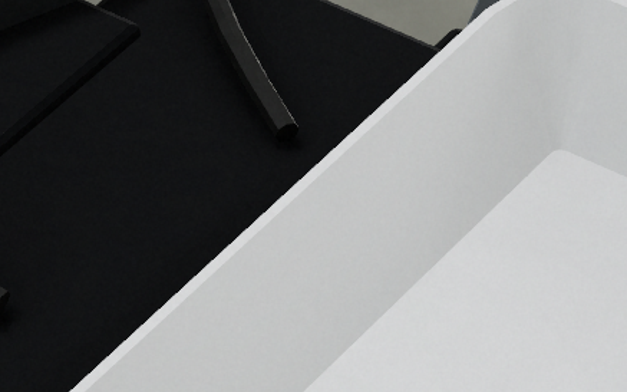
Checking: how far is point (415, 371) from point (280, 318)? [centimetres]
4 centimetres.
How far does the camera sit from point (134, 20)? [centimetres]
143 centimetres.
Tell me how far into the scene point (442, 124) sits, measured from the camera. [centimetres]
135 centimetres.
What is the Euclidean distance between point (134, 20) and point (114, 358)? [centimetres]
19 centimetres.
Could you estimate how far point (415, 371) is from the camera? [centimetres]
131 centimetres.
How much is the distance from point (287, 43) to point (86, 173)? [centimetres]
8 centimetres.
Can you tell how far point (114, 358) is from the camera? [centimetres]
126 centimetres.
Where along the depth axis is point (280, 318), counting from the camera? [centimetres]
130 centimetres.
